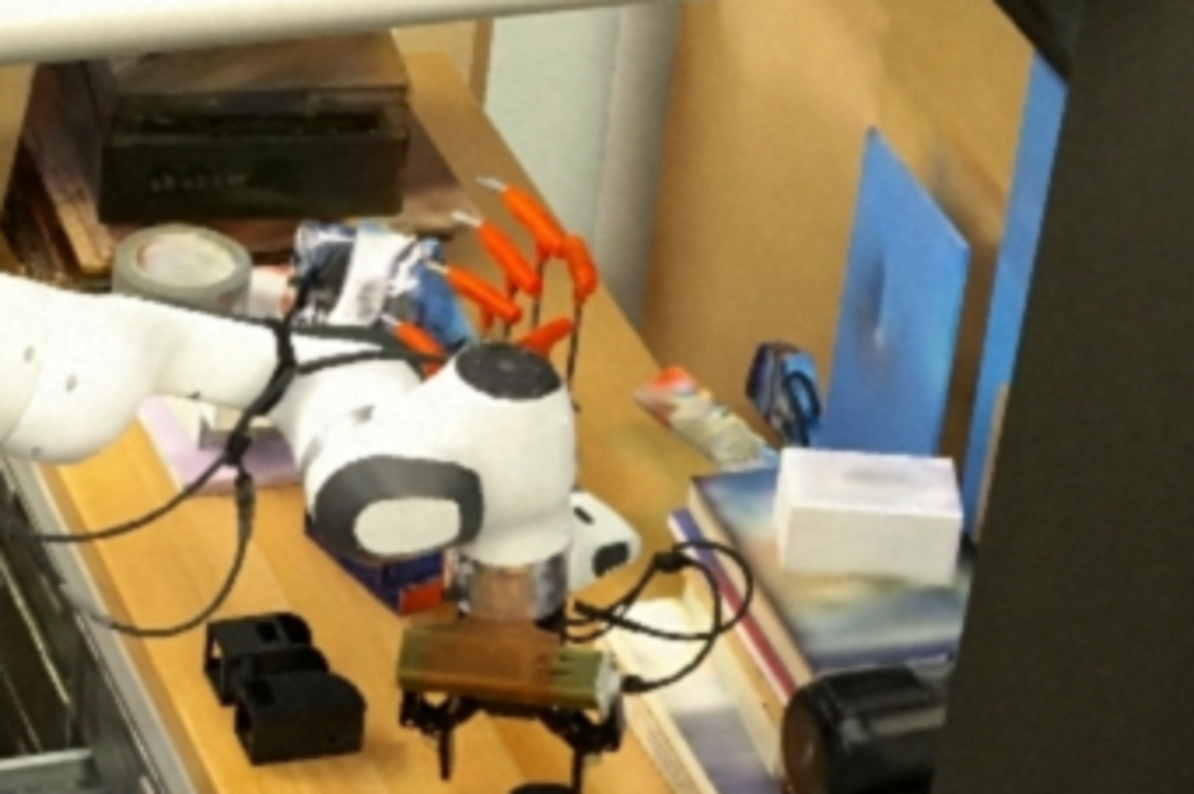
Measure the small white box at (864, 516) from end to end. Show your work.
Real size ≈ 13.2 cm
Opposite edges: (774, 510), (962, 523)
Size in the image = √((962 − 774)² + (523 − 510)²) = 188 px
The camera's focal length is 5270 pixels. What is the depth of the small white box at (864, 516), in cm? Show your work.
Depth = focal length × real size / size in the image = 5270 × 13.2 / 188 = 370.0 cm
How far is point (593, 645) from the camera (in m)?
3.852
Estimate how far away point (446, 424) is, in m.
3.378
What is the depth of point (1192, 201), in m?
2.204
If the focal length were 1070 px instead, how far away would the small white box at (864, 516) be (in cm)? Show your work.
Depth = focal length × real size / size in the image = 1070 × 13.2 / 188 = 75.1 cm
